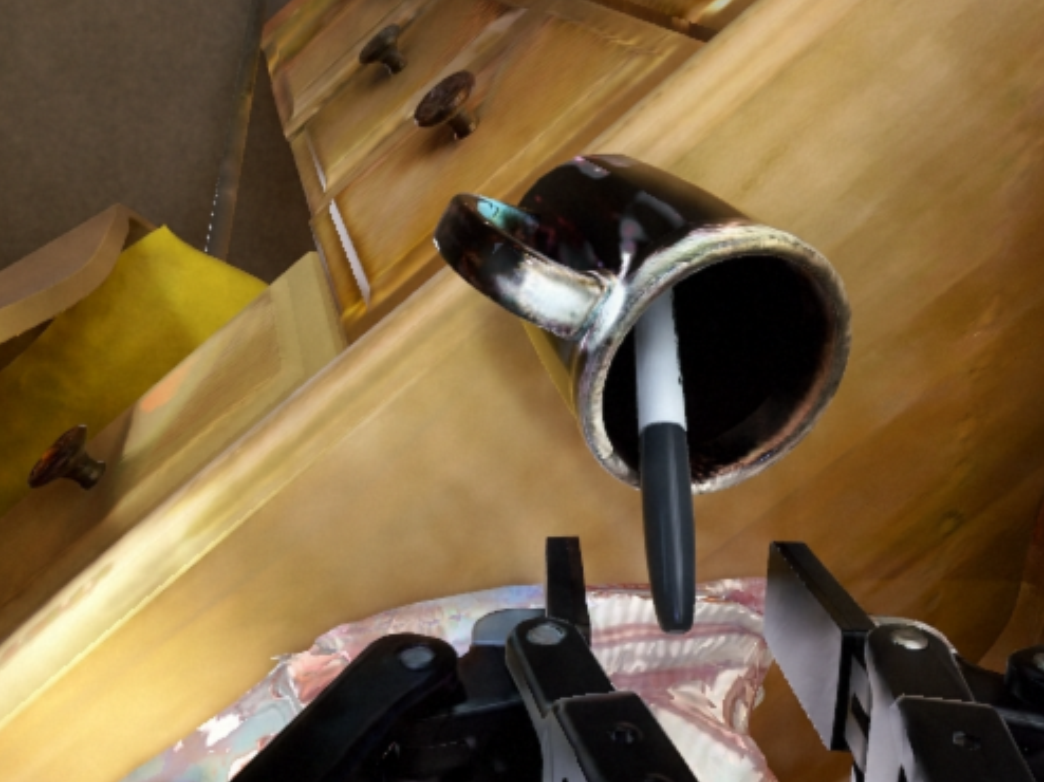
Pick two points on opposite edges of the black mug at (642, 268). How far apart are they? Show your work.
Actual size ≈ 10.5 cm
Opposite edges: (562, 163), (786, 456)
Size in the image = sqrt((786 - 562)^2 + (456 - 163)^2) = 369 px
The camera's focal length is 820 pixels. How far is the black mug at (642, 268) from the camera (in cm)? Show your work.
Depth = focal length * actual size / size in the image = 820 * 10.5 / 369 = 23.3 cm
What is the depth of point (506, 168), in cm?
31.0
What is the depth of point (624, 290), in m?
0.18
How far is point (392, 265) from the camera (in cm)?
31.6
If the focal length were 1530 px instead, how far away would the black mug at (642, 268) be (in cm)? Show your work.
Depth = focal length * actual size / size in the image = 1530 * 10.5 / 369 = 43.5 cm
